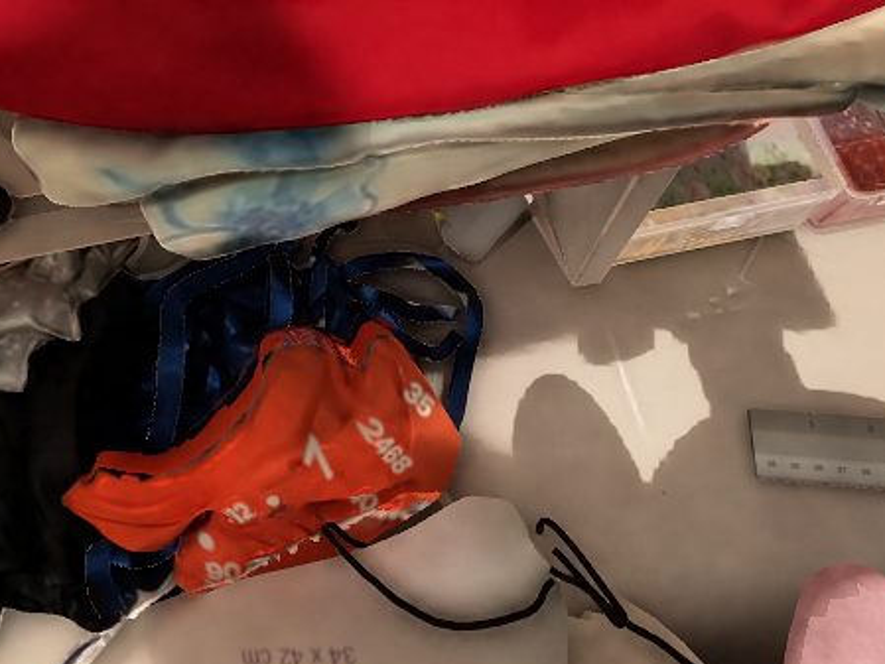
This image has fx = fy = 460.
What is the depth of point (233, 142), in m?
0.101
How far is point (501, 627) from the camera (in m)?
0.165
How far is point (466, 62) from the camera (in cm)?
8.6
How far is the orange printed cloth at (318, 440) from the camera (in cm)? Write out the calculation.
Actual size ≈ 13.4 cm
Edges: (167, 547), (419, 370)
Apparent size = sqrt((419 - 167)^2 + (547 - 370)^2) = 308 px
Depth = focal length * actual size / apparent size = 460 * 13.4 / 308 = 20.0 cm
